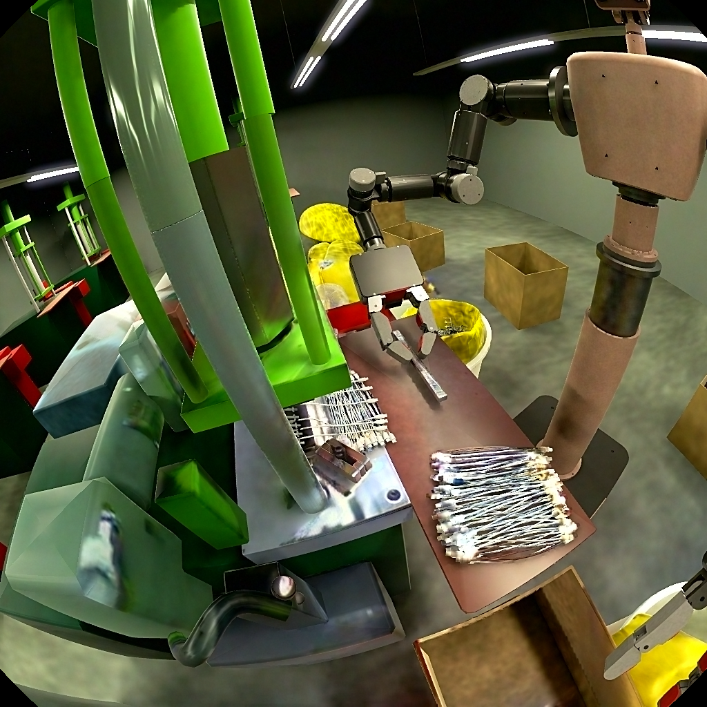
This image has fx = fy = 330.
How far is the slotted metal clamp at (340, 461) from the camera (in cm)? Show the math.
Physical span ≈ 4.7 cm
Edge pixels: (335, 471), (350, 447)
Span in pixels = √((350 − 335)² + (471 − 447)²) = 28 px
Depth = focal length × physical span ÷ span in pixels = 330 × 4.7 ÷ 28 = 55.4 cm
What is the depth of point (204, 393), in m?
0.377
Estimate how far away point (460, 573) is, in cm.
35.1
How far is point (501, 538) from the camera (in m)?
0.375
